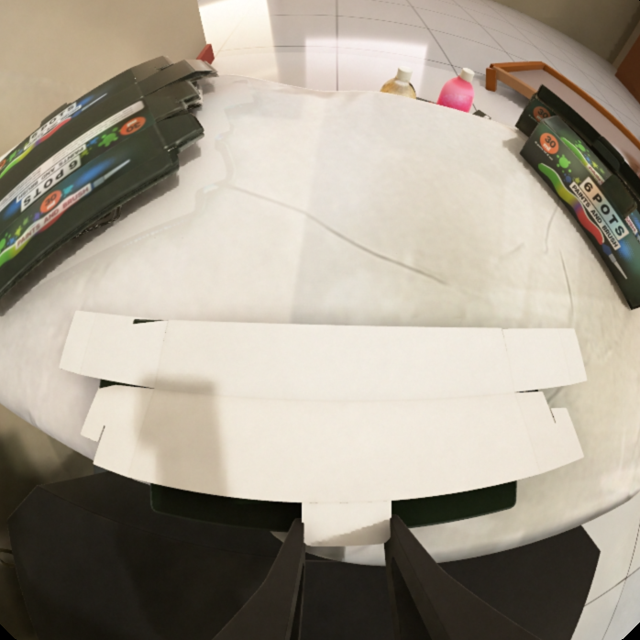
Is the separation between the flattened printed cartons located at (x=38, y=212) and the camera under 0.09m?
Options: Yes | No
No
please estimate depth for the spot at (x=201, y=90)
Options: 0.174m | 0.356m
0.174m
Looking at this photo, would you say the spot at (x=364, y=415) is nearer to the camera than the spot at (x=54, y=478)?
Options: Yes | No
Yes
